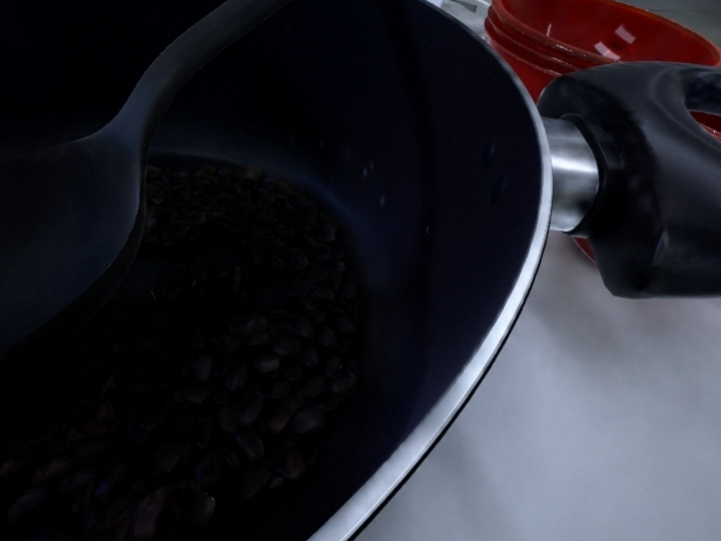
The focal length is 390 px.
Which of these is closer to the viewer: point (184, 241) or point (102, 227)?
point (102, 227)
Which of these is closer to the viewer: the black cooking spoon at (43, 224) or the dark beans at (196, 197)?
the black cooking spoon
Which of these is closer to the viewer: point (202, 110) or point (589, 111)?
point (589, 111)
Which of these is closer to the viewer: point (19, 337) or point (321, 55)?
point (19, 337)
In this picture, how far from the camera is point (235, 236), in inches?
7.5 in
